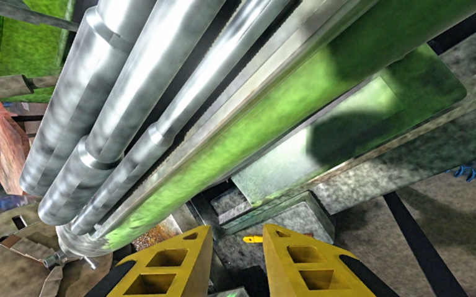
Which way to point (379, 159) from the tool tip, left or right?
Looks like right.
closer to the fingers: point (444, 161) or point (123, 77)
Point (123, 77) is closer.
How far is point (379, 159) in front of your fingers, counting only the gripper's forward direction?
Point (379, 159) is 0.192 metres ahead.
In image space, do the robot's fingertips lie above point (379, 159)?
No.
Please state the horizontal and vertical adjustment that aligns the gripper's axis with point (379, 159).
It's 0.226 metres right and 0.058 metres down in the gripper's frame.
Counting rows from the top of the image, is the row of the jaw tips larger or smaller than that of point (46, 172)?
The row number is larger for the jaw tips.
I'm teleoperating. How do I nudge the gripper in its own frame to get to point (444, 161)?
The TCP reaches point (444, 161) after a tool-frame translation of 0.289 metres right, 0.044 metres down and 0.160 metres forward.
